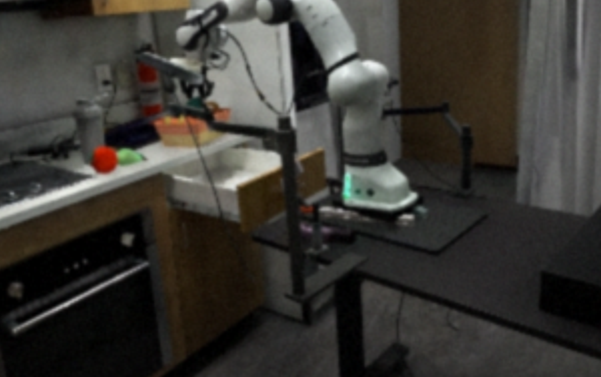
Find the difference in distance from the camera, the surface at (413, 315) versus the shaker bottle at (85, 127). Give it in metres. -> about 0.66 m
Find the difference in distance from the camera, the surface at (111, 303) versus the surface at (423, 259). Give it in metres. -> about 0.41 m
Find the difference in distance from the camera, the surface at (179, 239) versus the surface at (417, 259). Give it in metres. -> about 0.64 m
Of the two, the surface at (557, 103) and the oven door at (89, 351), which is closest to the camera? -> the oven door at (89, 351)
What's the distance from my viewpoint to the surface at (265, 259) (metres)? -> about 2.51 m
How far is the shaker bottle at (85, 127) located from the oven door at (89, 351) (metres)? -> about 0.71 m
